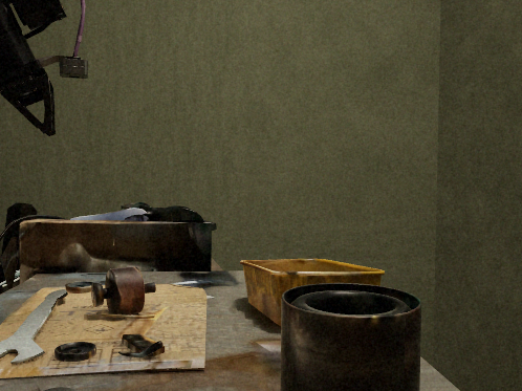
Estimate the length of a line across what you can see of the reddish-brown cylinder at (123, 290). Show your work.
Real size ≈ 8.7 cm
Endpoints: (91, 290), (155, 290)
Size in the image = 155 - 91 = 64 px
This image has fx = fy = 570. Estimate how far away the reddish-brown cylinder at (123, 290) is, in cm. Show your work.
Depth = focal length · real size / size in the image = 570 · 8.7 / 64 = 77.5 cm
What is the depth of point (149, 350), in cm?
60.3
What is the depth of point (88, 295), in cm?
88.2
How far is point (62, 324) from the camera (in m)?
0.725
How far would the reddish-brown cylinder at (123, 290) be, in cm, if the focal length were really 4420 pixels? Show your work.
Depth = focal length · real size / size in the image = 4420 · 8.7 / 64 = 600.8 cm
